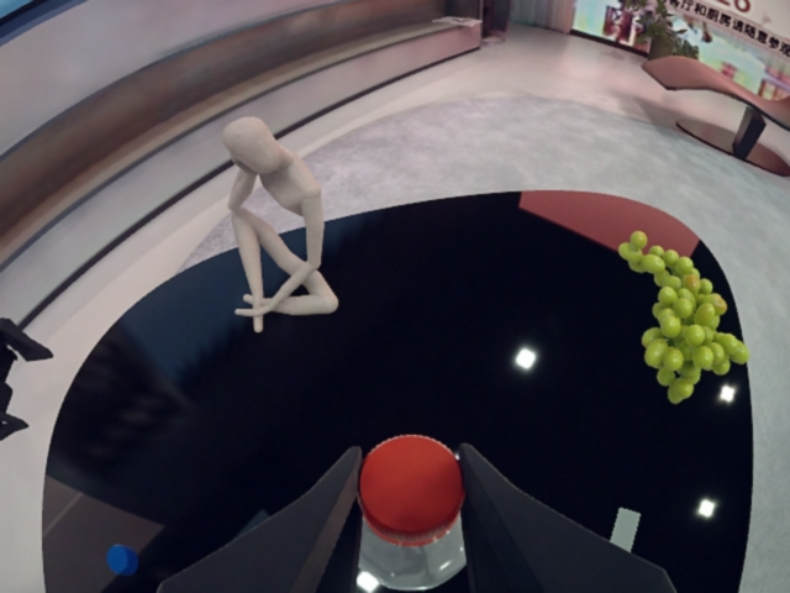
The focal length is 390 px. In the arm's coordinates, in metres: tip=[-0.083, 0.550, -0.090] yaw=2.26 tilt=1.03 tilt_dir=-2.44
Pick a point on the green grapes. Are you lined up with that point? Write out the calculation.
Green grapes: at (678, 294)
Spot straight below the gripper: (410, 465)
Gap right in the picture ≈ 0.276 m
Gap up in the picture ≈ 0.178 m
Picture right, in the arm's axes = (cos(yaw), sin(yaw)) = (cos(2.26), sin(2.26)) = (-0.636, 0.772)
Picture up, in the arm's axes = (-sin(yaw), cos(yaw)) = (-0.772, -0.636)
Move = gap right × picture right + gap up × picture up = 0.276 × (-0.636, 0.772) + 0.178 × (-0.772, -0.636) = (-0.313, 0.100) m
New position = tip + move = (-0.083, 0.550) + (-0.313, 0.100) = (-0.396, 0.650) m
Distance to move = √((-0.313)² + 0.100²) = 0.329 m
Lined up (within 0.02 m)? 0.329 ≥ 0.02, so no
